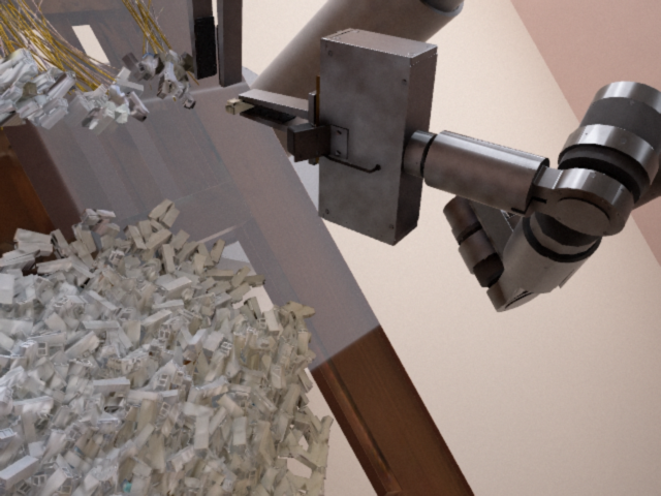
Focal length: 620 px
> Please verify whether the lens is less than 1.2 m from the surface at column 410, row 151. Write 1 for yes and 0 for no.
1
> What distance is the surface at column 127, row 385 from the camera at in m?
0.504 m.
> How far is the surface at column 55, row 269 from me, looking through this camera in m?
0.532 m.
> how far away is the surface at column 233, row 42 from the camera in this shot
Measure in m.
0.535 m.
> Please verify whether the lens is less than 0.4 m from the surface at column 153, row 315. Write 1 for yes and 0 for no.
0
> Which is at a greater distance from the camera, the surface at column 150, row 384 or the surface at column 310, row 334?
The surface at column 310, row 334.
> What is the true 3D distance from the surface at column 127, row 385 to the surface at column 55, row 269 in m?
0.121 m.
